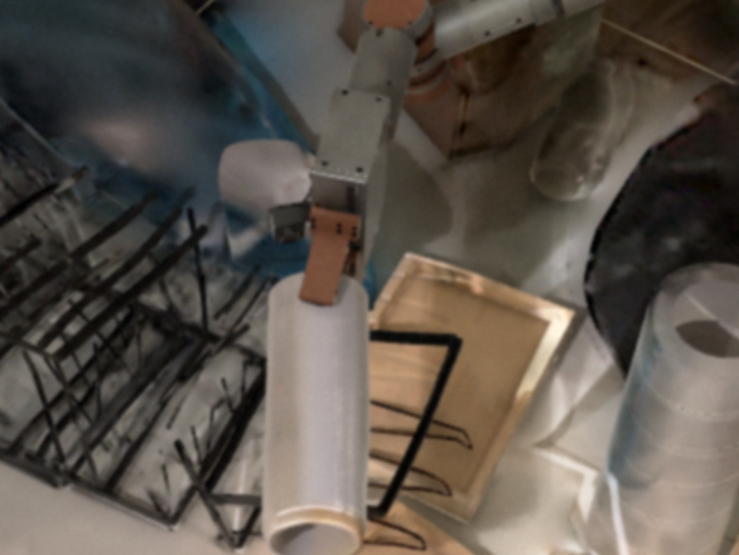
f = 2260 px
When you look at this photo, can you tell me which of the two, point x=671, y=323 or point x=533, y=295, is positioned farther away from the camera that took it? Point x=533, y=295
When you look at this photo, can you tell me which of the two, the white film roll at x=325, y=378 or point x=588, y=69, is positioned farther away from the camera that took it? Point x=588, y=69
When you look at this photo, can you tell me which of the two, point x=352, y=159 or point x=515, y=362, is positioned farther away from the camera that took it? Point x=515, y=362
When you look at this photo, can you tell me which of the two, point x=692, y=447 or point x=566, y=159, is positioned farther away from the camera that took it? Point x=566, y=159
